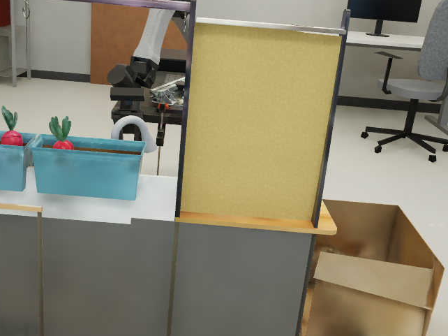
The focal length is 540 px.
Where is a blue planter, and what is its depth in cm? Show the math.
Position in the image: (113, 162)
Edge pixels: (33, 162), (140, 171)
Size in pixels = √((140 - 33)² + (171 - 162)²) = 107 px
True size ≈ 24.7 cm
Depth = focal length × true size / size in pixels = 540 × 24.7 / 107 = 124.7 cm
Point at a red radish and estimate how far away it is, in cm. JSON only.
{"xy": [15, 137], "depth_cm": 126.9}
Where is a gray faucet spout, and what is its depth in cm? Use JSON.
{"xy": [121, 122], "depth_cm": 132.7}
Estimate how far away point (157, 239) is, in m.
1.346
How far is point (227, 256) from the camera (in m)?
1.354
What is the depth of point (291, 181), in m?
1.314
